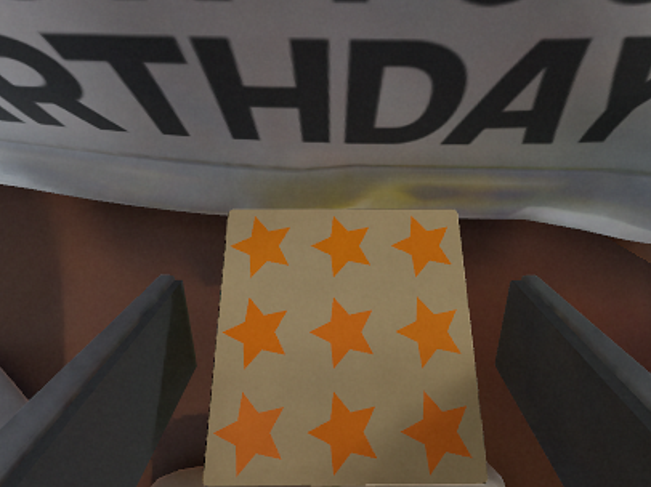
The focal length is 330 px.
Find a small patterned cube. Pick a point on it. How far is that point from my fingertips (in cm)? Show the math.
Where the fingertips would meet: at (347, 325), depth ≈ 9.0 cm
Small patterned cube: at (305, 338), depth ≈ 7.0 cm
Forward = object depth - fingertip depth = 7.0 - 9.0 = -2.0 cm
Right of the fingertips ≈ -1.0 cm
Down from the fingertips ≈ -0.4 cm
Straight-line distance = √(forward² + right² + down²) = √((-2.0)² + (-1.0)² + (-0.4)²) = 2.3 cm
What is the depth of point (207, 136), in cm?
7.0
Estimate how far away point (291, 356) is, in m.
0.07
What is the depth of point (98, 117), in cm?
6.7
